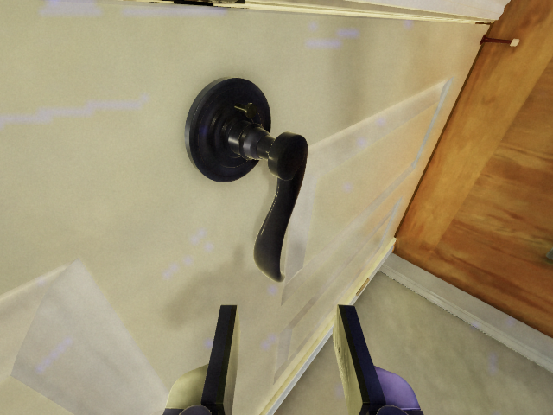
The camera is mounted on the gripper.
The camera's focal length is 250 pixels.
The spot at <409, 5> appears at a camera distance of 25.2 centimeters.
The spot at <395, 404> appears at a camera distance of 7.9 centimeters.
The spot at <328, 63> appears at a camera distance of 20.6 centimeters.
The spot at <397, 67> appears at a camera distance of 31.9 centimeters.
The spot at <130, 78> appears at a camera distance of 10.6 centimeters.
